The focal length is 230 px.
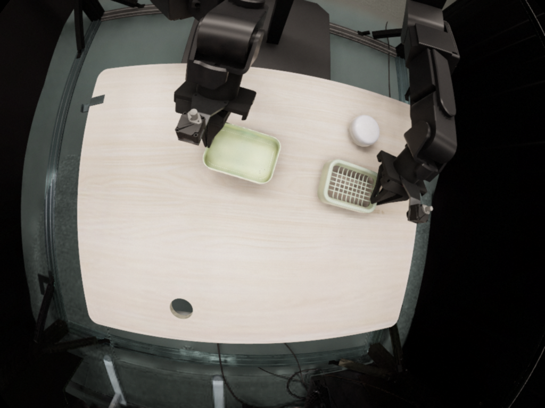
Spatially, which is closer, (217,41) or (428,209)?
(217,41)

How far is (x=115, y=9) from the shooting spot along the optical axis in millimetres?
825

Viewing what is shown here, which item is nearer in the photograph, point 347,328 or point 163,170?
point 163,170

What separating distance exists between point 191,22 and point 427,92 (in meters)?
1.274

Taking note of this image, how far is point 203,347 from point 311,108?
1.234m

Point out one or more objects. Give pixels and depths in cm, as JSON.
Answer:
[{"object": "light green basket", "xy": [324, 184], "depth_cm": 41.8}, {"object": "light green tray", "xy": [248, 156], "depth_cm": 39.1}]

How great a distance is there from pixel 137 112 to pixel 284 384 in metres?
1.561

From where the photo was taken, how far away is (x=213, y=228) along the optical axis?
0.421 metres

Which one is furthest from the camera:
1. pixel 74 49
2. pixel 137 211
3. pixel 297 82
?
pixel 74 49

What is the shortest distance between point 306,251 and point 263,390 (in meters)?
1.278

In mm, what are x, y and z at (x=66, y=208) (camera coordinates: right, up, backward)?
(-1108, -24, -884)

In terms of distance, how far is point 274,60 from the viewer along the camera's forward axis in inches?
31.03

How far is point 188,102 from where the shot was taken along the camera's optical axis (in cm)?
25.8

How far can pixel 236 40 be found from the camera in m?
0.196

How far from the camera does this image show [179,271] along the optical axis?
0.413 metres

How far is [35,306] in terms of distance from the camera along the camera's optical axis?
2.735 feet

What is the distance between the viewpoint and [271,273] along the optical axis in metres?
0.443

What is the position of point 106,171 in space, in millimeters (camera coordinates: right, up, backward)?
(-338, 65, -378)
